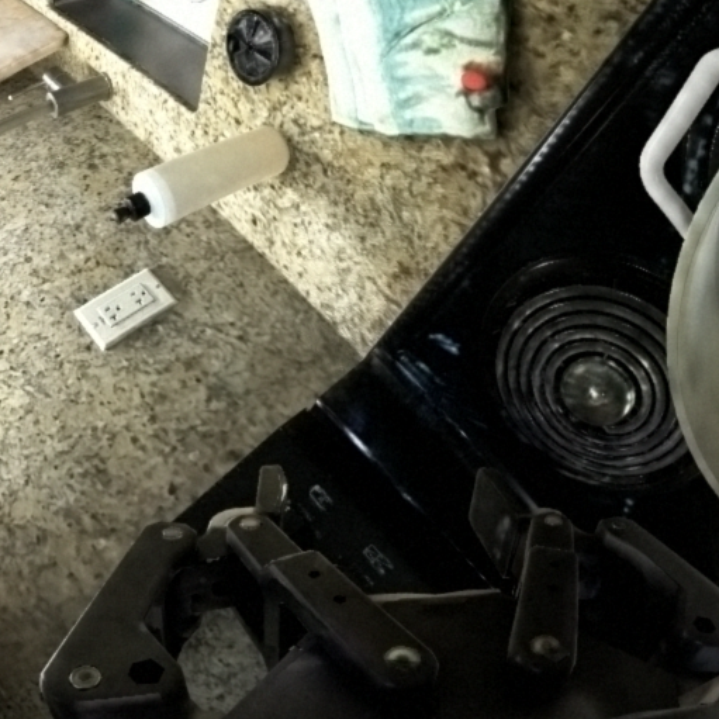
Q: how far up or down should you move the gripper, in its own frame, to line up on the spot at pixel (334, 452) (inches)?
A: For the arm to point straight at the spot at pixel (334, 452), its up/down shift in gripper coordinates is 3.8 in down.
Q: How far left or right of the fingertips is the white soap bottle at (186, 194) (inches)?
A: 5.3 in left or so.
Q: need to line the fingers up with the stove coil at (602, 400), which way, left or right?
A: Going by the photo, right.
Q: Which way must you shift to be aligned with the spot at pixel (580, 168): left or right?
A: For the spot at pixel (580, 168), it's right.
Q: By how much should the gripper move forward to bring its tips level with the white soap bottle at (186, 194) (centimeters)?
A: Something like 32.5 cm.
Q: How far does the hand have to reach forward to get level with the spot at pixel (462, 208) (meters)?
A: Still 0.280 m.
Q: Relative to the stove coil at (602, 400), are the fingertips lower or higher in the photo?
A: In the photo, the fingertips appear lower than the stove coil at (602, 400).
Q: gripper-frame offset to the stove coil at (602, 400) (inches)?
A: Move the gripper 8.4 in right, 0.7 in down and 6.5 in forward.
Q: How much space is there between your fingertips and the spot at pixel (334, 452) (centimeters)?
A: My estimate: 28.7 cm.
